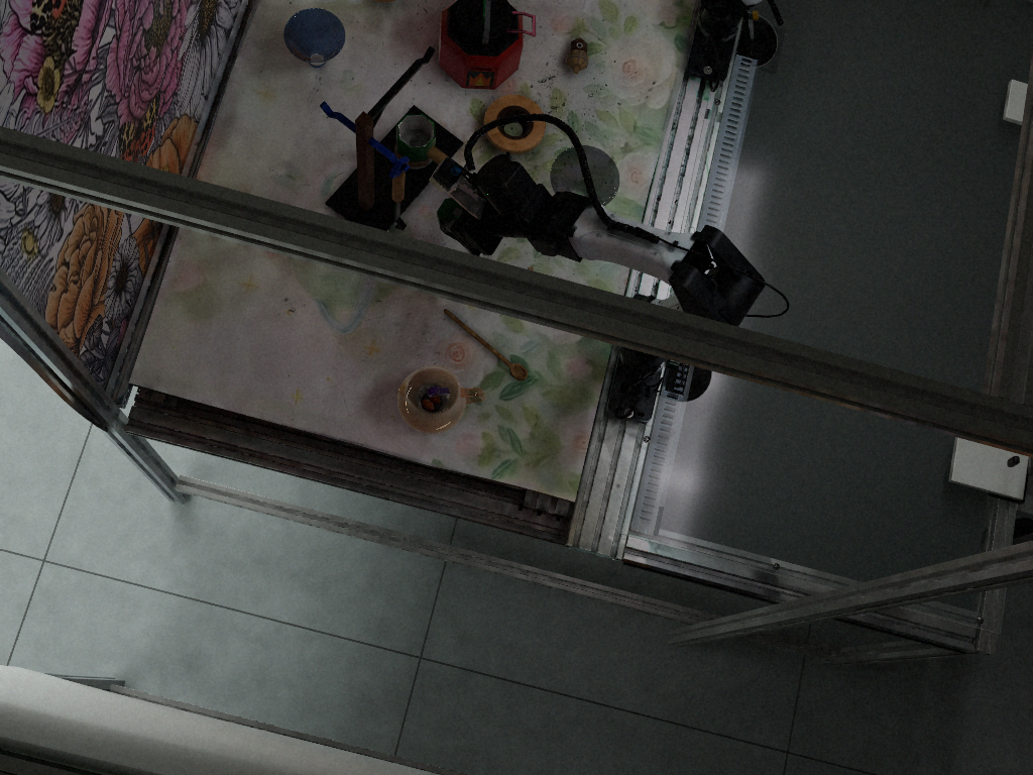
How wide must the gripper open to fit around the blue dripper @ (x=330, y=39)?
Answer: 0.3 ft
